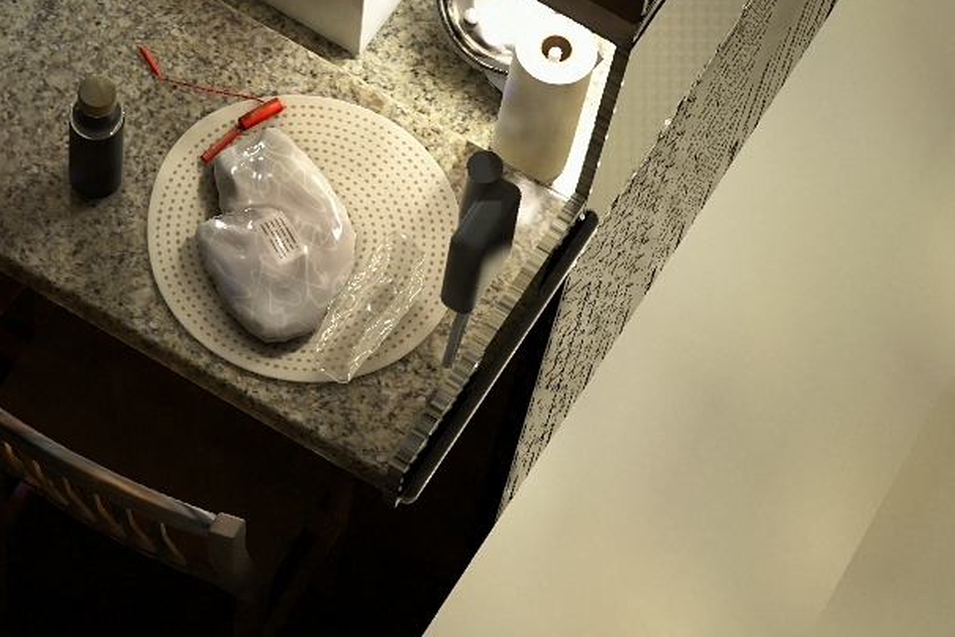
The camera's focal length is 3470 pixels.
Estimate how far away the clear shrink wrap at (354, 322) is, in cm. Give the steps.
True span ≈ 20.4 cm
Edge pixels: (316, 368), (418, 247)
Span in the image = √((418 - 316)² + (368 - 247)²) = 158 px
Distance from the camera = focal length × true span / span in the image = 3470 × 20.4 / 158 = 448.0 cm
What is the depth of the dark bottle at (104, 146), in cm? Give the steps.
True span ≈ 7.1 cm
Edge pixels: (69, 146), (124, 146)
Span in the image = 124 - 69 = 55 px
Distance from the camera = focal length × true span / span in the image = 3470 × 7.1 / 55 = 447.9 cm
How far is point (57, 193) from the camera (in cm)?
458.4
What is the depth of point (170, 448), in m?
4.80
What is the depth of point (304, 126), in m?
4.65
